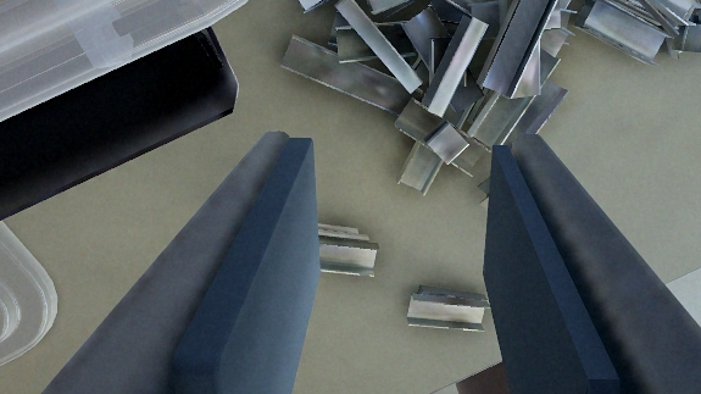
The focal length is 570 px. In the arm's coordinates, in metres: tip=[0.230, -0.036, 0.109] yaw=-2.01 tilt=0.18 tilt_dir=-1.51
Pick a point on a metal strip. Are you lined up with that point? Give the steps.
Metal strip: at (526, 35)
Spot straight below the gripper: (342, 64)
Offset right in the picture: about 0.062 m
Offset up in the picture: about 0.013 m
Picture right, in the arm's axes = (cos(yaw), sin(yaw)) = (cos(-2.01), sin(-2.01)) = (-0.425, -0.905)
Picture up, in the arm's axes = (-sin(yaw), cos(yaw)) = (0.905, -0.425)
Move = offset right * picture right + offset up * picture up = 0.062 * (-0.425, -0.905) + 0.013 * (0.905, -0.425) = (-0.015, -0.062) m
Goal = tip + move = (0.230, -0.036) + (-0.015, -0.062) = (0.215, -0.098) m
Distance to move = sqrt((-0.015)^2 + (-0.062)^2) = 0.064 m
Lined up (within 0.02 m)? 0.064 >= 0.02, so no
